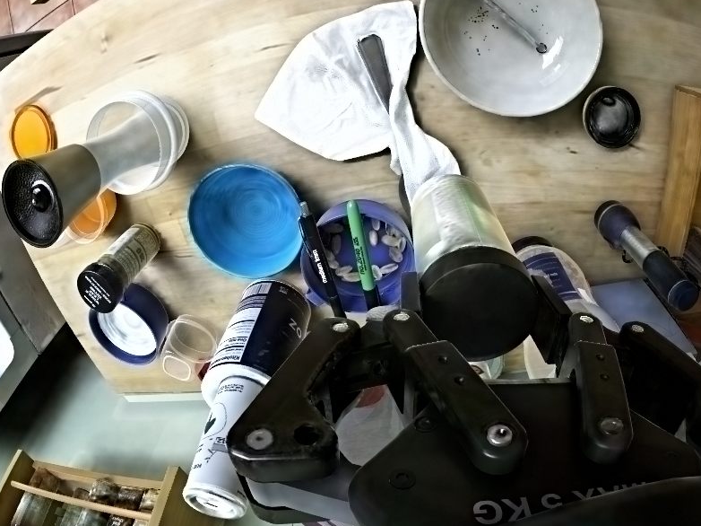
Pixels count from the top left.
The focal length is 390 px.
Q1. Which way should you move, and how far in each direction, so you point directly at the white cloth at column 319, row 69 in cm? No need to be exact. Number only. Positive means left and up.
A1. [10, 12]

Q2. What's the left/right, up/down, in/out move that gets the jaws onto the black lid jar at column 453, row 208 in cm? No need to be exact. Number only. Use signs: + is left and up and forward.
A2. [1, 3, 3]

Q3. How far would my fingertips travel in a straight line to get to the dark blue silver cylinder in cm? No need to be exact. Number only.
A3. 25

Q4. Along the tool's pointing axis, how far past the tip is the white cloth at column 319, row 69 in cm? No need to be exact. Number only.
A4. 19

